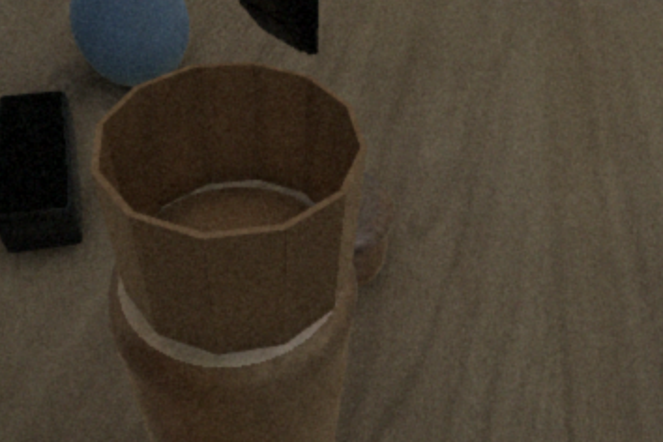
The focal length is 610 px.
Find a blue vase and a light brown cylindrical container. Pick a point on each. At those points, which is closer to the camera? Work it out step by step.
Blue vase: at (111, 29), depth ≈ 42.5 cm
Light brown cylindrical container: at (238, 328), depth ≈ 13.2 cm
Depths: 13.2 < 42.5
Answer: light brown cylindrical container
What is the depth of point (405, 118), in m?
0.483
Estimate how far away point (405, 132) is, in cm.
47.1
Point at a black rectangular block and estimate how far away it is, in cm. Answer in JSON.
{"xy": [25, 169], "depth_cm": 36.3}
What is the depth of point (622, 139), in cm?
48.6
